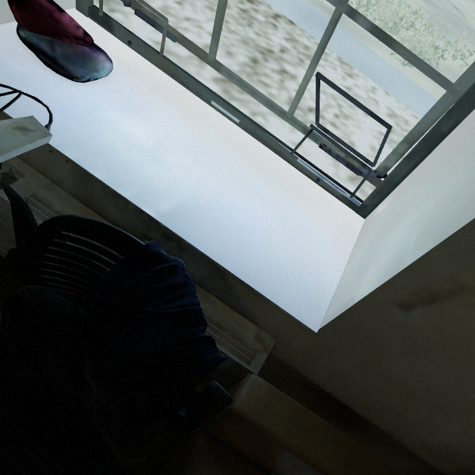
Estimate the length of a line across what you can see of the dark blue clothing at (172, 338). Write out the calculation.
True span ~ 28.5 cm
Opposite edges: (112, 268), (207, 378)
Span in the image = sqrt((207 - 112)**2 + (378 - 268)**2) = 145 px
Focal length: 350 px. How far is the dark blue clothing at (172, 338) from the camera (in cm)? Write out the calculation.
Depth = focal length * true span / span in the image = 350 * 28.5 / 145 = 68.8 cm
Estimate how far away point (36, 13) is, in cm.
93.6
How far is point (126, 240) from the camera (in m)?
0.71
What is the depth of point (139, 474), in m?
1.18
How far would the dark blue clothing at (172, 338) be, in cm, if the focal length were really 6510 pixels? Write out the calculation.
Depth = focal length * true span / span in the image = 6510 * 28.5 / 145 = 1279.6 cm
